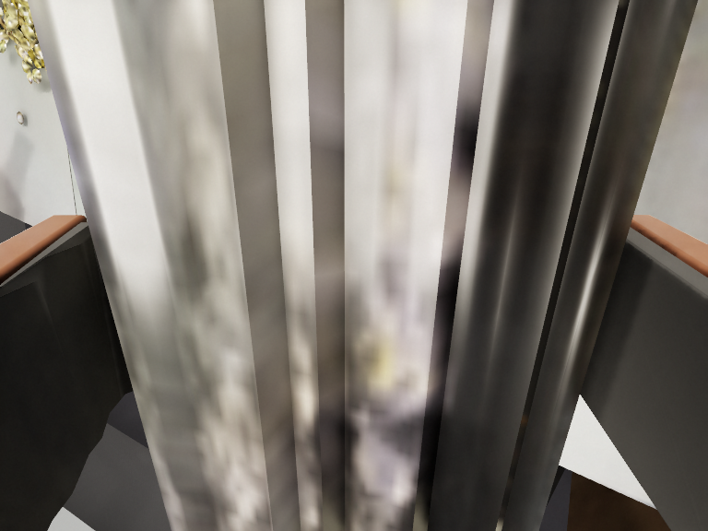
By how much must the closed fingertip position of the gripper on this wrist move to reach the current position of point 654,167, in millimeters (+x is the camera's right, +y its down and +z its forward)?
(160, -58, 182)

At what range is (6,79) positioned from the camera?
0.47 metres

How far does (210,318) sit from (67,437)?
0.02 m

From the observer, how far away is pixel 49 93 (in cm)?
44.9

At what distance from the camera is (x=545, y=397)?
64mm

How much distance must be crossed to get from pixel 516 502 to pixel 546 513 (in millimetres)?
1442

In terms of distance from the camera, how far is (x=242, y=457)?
0.187ft

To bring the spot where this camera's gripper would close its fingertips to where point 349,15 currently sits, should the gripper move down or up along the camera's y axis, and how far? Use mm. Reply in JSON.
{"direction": "up", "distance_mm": 27}

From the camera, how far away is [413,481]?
0.07 m

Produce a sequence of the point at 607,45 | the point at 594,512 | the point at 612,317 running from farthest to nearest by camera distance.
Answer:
the point at 594,512, the point at 612,317, the point at 607,45

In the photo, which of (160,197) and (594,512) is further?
(594,512)

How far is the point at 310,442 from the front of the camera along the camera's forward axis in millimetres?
59

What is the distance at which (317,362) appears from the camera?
2.05 inches

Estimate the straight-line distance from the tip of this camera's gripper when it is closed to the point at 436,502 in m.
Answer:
0.03

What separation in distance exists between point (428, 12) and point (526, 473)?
6.5 centimetres

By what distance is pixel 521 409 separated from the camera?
6.0 cm

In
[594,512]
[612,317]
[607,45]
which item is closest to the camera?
[607,45]

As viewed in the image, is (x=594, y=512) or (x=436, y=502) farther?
(x=594, y=512)

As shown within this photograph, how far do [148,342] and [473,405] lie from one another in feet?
0.13

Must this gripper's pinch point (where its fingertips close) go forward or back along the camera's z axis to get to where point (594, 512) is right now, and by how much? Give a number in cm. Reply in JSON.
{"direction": "forward", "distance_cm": 76.2}

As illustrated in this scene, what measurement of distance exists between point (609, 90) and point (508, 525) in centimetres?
6.7

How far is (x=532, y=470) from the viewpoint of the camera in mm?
70

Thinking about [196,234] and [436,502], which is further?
[436,502]

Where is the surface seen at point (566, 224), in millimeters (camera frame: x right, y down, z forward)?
(22, -4, 49)

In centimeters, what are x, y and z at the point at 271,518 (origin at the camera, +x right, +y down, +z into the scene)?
(-1.1, 3.3, 6.0)

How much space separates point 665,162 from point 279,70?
272mm

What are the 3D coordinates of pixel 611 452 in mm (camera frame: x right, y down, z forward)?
(175, 127, 318)
